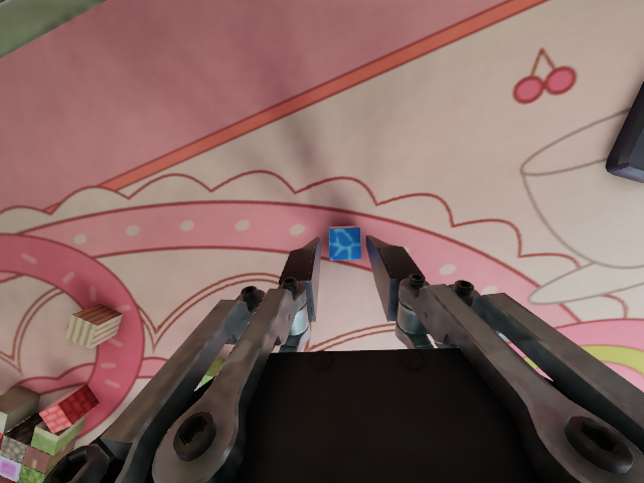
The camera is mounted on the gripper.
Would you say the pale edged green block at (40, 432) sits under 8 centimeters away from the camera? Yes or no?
No.
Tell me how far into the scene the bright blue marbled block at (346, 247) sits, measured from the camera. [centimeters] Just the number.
13
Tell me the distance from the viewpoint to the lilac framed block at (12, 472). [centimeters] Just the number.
17
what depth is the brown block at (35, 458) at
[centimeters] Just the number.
17
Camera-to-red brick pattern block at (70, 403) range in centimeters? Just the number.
17
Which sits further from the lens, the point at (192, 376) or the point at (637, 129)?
point at (637, 129)
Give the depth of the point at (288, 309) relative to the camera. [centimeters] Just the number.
6
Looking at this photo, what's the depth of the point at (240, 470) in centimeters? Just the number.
3
